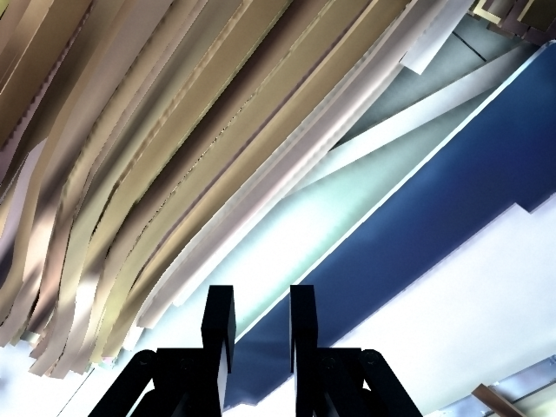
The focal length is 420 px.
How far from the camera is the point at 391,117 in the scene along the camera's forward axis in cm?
15.6

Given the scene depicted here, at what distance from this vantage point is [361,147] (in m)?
0.163

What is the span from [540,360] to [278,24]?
18.4cm

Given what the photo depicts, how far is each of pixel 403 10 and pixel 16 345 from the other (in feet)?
0.902

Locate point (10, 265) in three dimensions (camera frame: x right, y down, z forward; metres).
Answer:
(-0.124, 0.026, 0.197)

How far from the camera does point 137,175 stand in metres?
0.163

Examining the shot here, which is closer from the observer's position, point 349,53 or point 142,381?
point 142,381

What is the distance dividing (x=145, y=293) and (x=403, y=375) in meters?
0.132

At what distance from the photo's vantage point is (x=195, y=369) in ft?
0.323

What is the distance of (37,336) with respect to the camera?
0.236 m

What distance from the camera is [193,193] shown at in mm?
169

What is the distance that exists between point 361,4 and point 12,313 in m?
0.220

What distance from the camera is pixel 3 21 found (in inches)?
5.23

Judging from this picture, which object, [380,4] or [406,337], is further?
[406,337]

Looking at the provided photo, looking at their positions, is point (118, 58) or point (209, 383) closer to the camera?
point (209, 383)

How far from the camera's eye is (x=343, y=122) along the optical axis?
0.485 ft

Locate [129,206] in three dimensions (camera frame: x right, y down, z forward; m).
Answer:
(-0.061, -0.001, 0.173)
